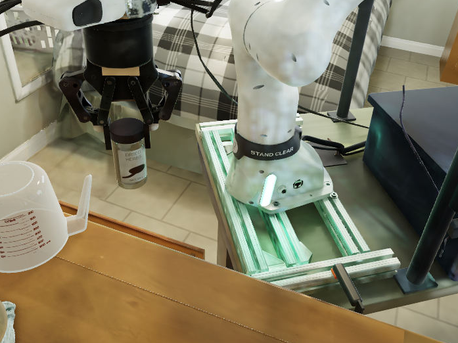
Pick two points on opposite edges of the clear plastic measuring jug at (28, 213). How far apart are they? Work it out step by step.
Actual size ≈ 15.8 cm
Endpoints: (28, 161), (28, 270)
Apparent size = 270 − 161 = 109 px
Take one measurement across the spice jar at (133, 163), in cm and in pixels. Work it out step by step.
Actual size ≈ 4.0 cm
Endpoints: (114, 165), (146, 162)
Apparent size = √((146 − 114)² + (165 − 162)²) = 32 px
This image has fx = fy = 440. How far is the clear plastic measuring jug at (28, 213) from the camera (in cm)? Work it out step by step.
Depth = focal length × actual size / apparent size = 440 × 15.8 / 109 = 63.8 cm
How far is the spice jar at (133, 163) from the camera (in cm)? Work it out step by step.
Depth = focal length × actual size / apparent size = 440 × 4.0 / 32 = 55.0 cm
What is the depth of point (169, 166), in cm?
221.7
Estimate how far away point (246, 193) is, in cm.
86.3
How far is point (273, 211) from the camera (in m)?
0.851
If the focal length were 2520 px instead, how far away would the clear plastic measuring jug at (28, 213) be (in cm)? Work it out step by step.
Depth = focal length × actual size / apparent size = 2520 × 15.8 / 109 = 365.3 cm
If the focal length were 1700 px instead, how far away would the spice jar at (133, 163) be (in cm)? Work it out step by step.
Depth = focal length × actual size / apparent size = 1700 × 4.0 / 32 = 212.5 cm
